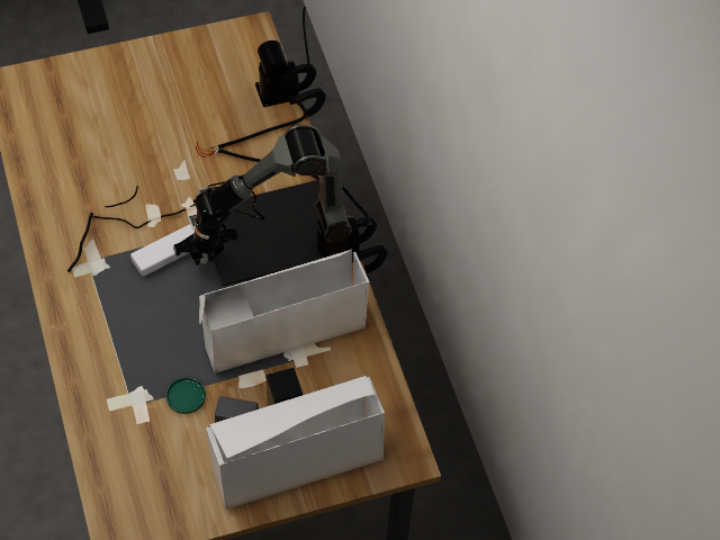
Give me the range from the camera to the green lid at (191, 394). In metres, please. approximately 3.35 m
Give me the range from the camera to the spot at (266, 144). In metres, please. approximately 3.74 m
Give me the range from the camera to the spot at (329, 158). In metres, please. approximately 3.23 m
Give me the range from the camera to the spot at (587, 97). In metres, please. approximately 2.70 m
